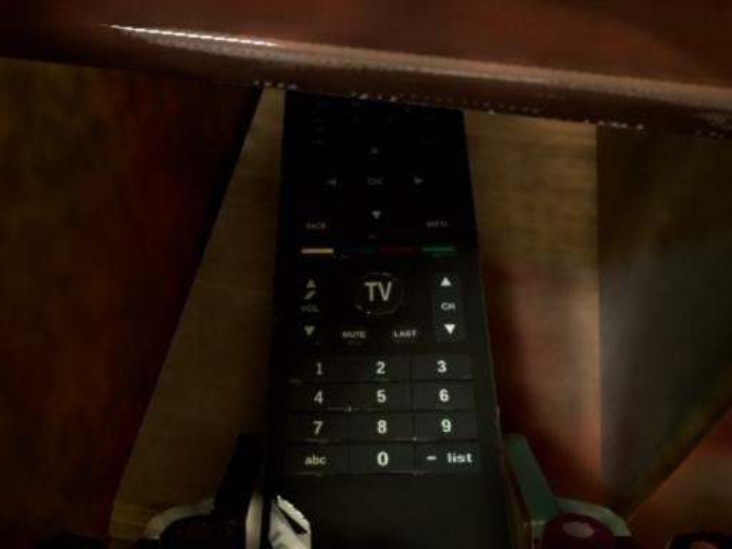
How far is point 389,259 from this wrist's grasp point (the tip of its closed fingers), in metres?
0.051

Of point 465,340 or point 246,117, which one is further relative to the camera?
point 246,117

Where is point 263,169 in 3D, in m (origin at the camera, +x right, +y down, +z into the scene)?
(-0.034, -0.035, 0.245)

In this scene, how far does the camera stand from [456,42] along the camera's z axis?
76 millimetres

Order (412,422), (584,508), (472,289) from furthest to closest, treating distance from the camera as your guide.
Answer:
1. (472,289)
2. (412,422)
3. (584,508)

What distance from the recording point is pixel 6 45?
0.266ft

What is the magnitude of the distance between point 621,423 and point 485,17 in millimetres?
122

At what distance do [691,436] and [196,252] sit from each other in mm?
149

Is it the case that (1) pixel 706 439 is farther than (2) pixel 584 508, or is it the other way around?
(1) pixel 706 439

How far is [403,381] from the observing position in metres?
0.169

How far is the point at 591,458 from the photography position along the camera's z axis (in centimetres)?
18.7

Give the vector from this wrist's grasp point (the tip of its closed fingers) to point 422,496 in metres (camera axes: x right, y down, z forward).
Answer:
(0.008, 0.001, -0.021)

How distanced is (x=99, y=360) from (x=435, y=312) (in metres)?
0.079

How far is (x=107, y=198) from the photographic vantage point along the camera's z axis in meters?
0.163

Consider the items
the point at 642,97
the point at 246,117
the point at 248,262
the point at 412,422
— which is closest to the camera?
the point at 642,97

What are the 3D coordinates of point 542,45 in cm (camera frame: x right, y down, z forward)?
(1.8, -2.3, 7.5)

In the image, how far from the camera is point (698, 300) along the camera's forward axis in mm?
132

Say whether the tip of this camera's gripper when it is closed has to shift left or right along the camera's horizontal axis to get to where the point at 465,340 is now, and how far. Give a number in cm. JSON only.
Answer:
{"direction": "right", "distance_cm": 2.0}

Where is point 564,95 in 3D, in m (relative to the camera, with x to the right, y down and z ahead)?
(0.020, -0.018, 0.074)

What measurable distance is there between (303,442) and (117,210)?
0.067 m

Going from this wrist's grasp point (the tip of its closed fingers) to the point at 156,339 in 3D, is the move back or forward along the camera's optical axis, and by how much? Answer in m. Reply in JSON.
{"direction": "forward", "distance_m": 0.029}

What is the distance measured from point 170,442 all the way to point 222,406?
0.051ft

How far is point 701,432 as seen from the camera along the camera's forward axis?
0.432 feet

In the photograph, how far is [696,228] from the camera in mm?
138

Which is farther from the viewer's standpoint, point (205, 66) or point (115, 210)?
point (115, 210)

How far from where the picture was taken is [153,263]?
0.194 metres

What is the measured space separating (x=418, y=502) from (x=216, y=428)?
64 millimetres
